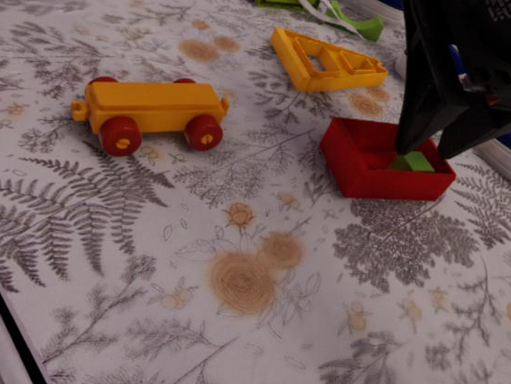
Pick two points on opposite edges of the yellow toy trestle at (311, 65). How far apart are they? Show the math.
Real size ≈ 11.2 cm
Opposite edges: (278, 55), (371, 85)
Size in pixels = √((371 - 278)² + (85 - 55)²) = 98 px
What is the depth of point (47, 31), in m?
0.412
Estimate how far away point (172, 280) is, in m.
0.281
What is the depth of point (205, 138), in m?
0.357
